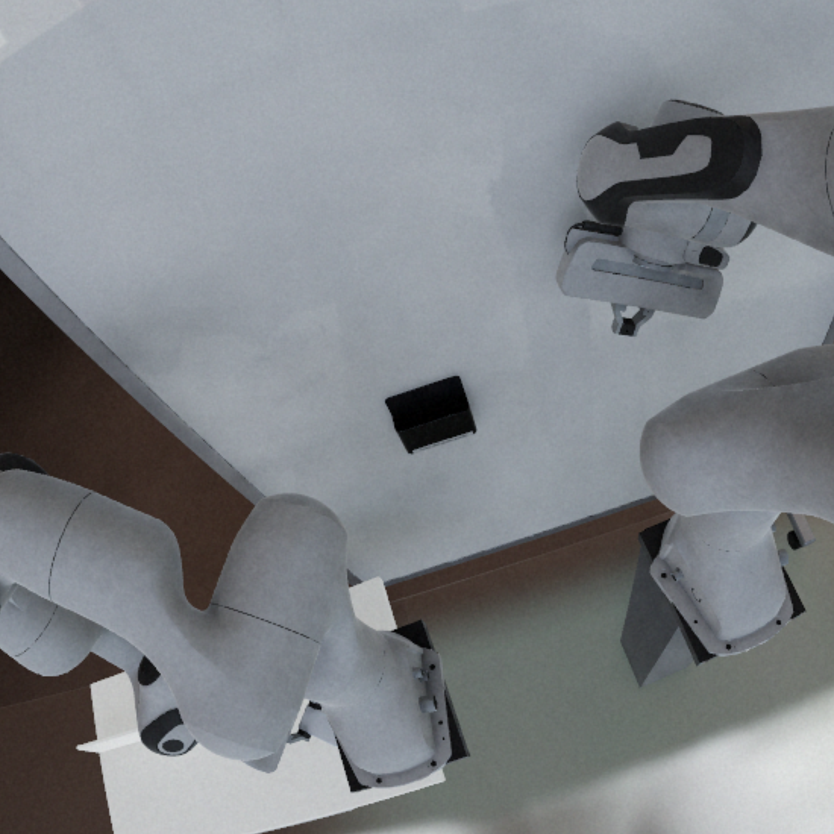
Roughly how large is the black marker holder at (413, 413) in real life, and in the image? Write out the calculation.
True span ≈ 13.1 cm
Edges: (394, 428), (468, 403)
Span in the image = √((468 - 394)² + (428 - 403)²) = 78 px
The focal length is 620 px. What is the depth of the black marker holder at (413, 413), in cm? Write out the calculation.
Distance = focal length · true span / span in the image = 620 · 13.1 / 78 = 104.1 cm
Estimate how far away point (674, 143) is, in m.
0.38
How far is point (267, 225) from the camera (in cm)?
63.0
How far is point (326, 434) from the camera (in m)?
1.01
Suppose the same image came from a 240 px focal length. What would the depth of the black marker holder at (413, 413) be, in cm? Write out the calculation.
Distance = focal length · true span / span in the image = 240 · 13.1 / 78 = 40.3 cm
